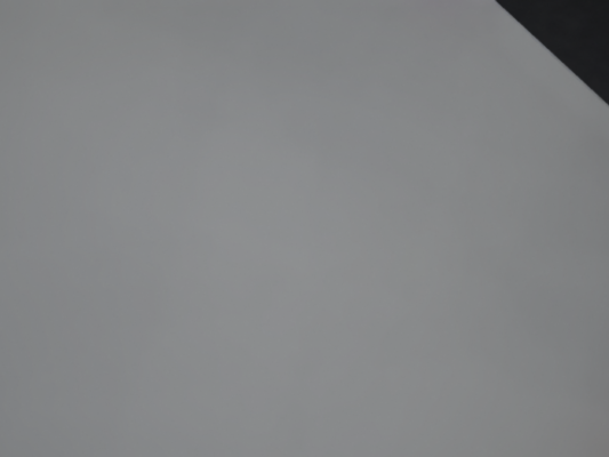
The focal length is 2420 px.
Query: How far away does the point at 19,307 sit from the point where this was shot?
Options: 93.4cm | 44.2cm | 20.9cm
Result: 44.2cm
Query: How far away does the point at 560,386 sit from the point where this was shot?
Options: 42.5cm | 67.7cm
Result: 42.5cm
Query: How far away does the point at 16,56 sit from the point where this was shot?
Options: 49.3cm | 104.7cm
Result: 49.3cm
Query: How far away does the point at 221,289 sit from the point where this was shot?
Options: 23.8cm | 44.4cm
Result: 44.4cm
